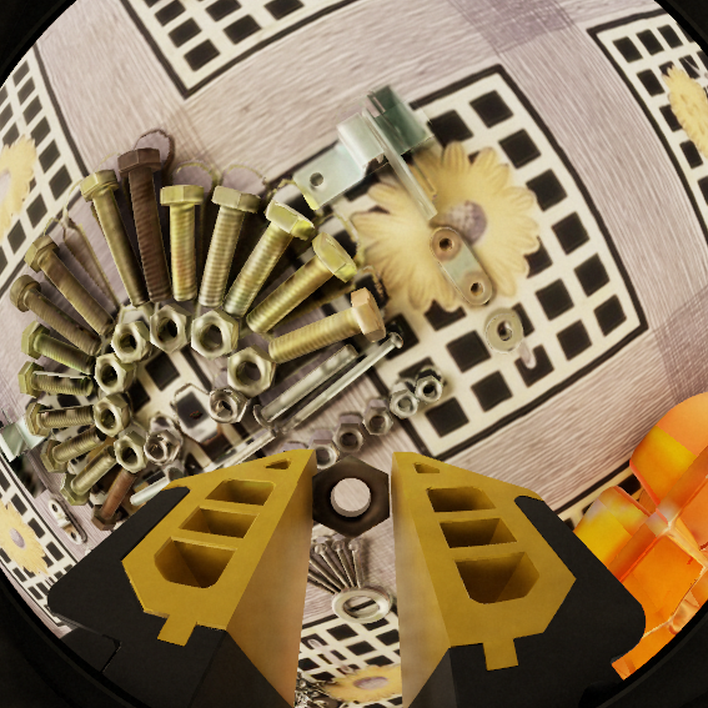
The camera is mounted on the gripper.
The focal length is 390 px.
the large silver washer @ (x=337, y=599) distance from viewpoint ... 172 millimetres
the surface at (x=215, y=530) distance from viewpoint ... 64 millimetres
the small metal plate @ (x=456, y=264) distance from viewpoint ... 137 millimetres
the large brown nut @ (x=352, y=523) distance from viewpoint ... 85 millimetres
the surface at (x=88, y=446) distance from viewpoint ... 152 millimetres
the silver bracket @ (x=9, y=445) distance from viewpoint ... 152 millimetres
